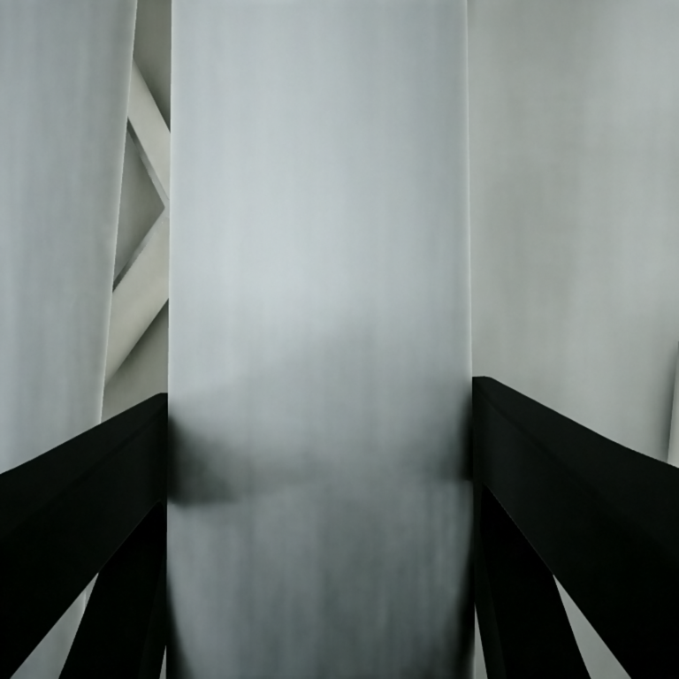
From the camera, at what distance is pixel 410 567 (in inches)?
3.13

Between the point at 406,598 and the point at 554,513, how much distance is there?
2.3 cm

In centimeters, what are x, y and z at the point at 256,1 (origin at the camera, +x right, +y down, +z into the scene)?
(-0.8, -3.2, 7.7)

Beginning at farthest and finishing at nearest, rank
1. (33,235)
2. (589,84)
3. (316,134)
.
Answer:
(589,84)
(33,235)
(316,134)

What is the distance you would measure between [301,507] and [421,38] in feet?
0.156

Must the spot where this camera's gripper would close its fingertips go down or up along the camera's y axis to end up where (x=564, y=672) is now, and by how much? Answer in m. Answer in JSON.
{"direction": "down", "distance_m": 0.021}

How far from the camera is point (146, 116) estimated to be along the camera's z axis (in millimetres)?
213

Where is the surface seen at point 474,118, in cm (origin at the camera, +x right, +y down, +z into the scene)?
(3.7, -6.1, 21.9)

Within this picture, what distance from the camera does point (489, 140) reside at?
21.8 centimetres

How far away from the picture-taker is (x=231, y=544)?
0.079 m

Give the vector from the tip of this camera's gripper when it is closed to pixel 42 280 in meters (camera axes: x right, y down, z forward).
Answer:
(-0.058, -0.023, 0.060)

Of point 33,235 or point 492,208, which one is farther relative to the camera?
point 492,208

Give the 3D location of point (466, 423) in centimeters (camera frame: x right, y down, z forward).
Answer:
(1.4, 0.9, 8.7)

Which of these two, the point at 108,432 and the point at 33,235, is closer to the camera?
the point at 108,432

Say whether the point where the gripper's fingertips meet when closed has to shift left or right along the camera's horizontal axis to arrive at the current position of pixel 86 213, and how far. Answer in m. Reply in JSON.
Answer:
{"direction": "left", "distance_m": 0.051}

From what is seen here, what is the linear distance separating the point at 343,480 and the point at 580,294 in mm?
155

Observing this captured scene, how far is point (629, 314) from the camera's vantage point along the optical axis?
21.3cm

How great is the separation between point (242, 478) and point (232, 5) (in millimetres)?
46

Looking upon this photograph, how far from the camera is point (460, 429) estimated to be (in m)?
0.085

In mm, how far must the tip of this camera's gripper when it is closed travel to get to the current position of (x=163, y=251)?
116

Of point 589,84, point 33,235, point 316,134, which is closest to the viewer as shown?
point 316,134

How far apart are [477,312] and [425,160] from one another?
0.142 meters

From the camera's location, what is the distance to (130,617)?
8.5 cm

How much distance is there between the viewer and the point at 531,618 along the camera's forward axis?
0.082 metres

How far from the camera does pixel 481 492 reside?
8.9 centimetres

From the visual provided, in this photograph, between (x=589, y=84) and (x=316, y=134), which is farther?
(x=589, y=84)
